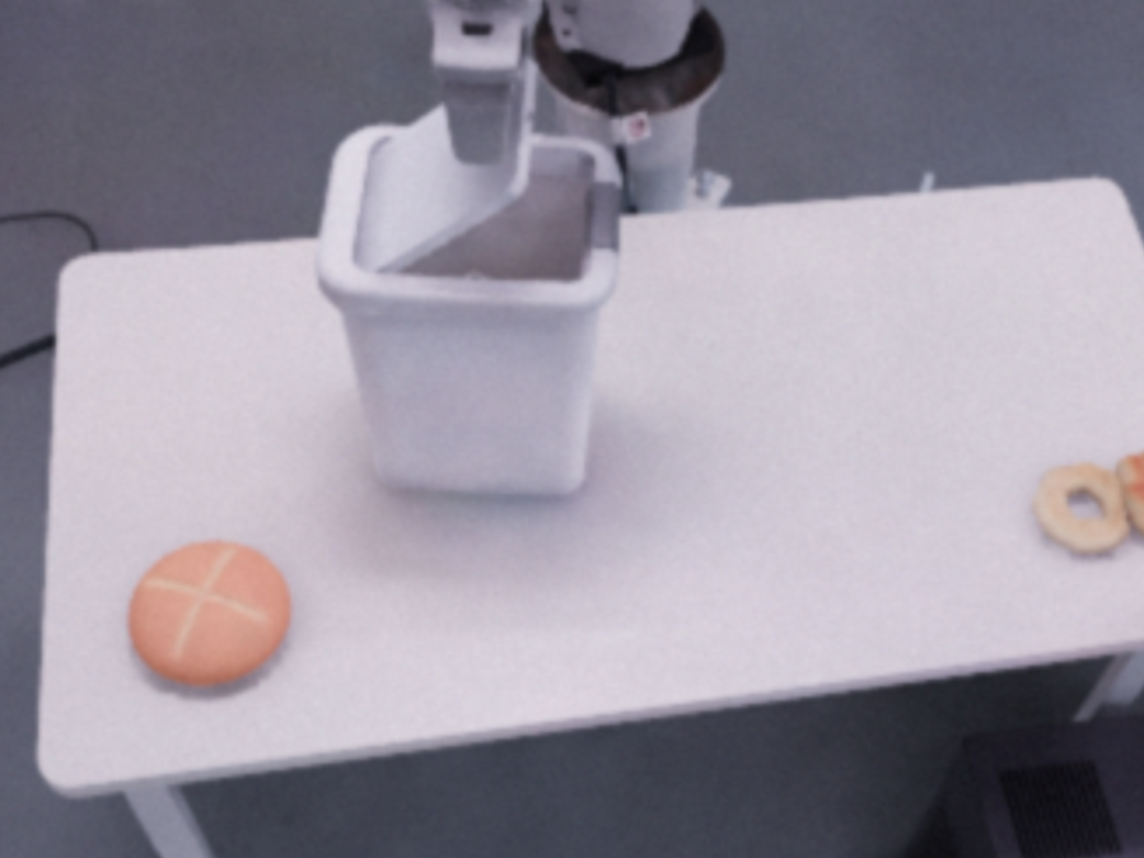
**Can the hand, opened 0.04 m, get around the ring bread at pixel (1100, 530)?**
no

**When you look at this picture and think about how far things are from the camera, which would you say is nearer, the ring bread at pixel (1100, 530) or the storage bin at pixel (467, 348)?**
The storage bin is nearer the lens.

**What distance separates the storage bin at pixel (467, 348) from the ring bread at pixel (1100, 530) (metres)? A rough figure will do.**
It's about 0.7 m.

